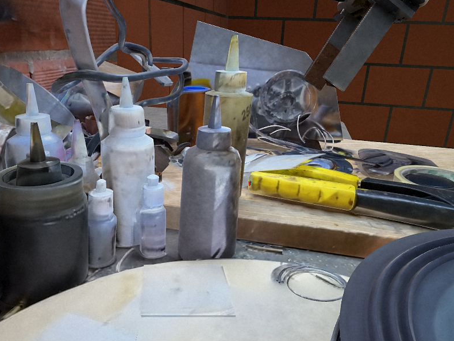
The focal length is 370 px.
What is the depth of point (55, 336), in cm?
22.0
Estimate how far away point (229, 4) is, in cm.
197.9
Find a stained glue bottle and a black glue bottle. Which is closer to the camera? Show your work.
Stained glue bottle: pixel (215, 236), depth ~ 30.2 cm
Black glue bottle: pixel (38, 203), depth ~ 24.1 cm
Depths: 24.1 < 30.2
Answer: black glue bottle
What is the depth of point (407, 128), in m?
2.008
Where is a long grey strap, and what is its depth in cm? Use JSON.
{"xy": [73, 23], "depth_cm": 31.4}
